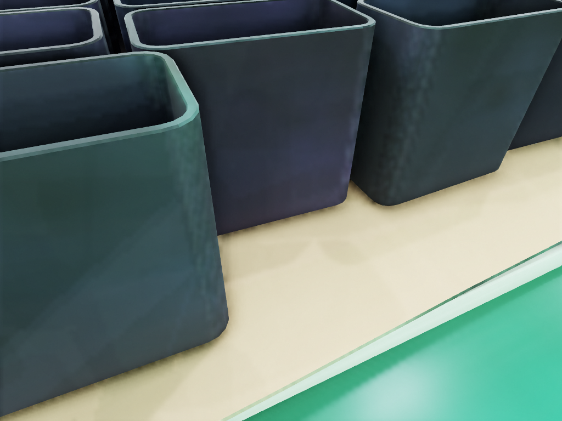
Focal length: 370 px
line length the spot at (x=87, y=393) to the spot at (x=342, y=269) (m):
0.062
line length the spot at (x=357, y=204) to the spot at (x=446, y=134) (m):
0.032
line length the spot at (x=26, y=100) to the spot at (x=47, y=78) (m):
0.006
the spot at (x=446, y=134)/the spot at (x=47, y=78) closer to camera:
spot at (x=47, y=78)
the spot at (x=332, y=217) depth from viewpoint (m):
0.112
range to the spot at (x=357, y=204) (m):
0.117
